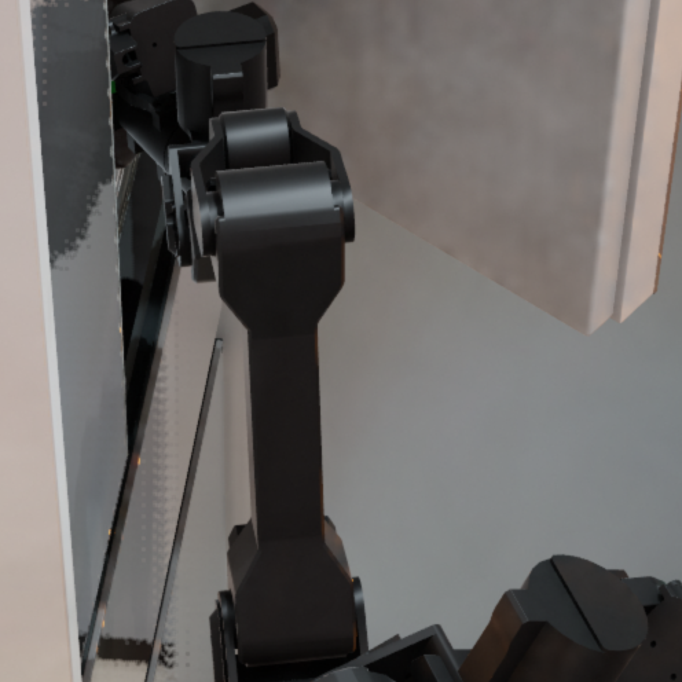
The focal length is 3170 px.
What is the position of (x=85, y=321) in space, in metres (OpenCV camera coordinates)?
(-0.148, -0.012, 1.841)

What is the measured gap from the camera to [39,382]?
1380 millimetres

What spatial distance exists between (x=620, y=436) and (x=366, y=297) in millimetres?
260

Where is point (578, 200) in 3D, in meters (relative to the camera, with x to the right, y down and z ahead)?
(0.155, -0.092, 2.074)

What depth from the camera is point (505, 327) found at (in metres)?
2.596

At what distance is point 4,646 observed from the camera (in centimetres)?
152.4

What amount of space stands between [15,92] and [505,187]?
2.939 ft

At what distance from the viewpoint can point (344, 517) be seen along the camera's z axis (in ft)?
9.180

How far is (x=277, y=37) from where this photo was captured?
6.898 feet

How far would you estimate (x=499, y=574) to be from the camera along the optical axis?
111.44 inches

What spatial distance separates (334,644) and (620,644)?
49.0cm

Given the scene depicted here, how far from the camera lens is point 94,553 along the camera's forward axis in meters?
1.974

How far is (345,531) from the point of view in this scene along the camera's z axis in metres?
2.812

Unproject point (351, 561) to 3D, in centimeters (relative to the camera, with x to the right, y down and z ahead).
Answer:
(0.9, 19.8, 284.2)

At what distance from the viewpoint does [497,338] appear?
8.554ft

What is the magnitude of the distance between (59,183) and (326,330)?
0.940 meters
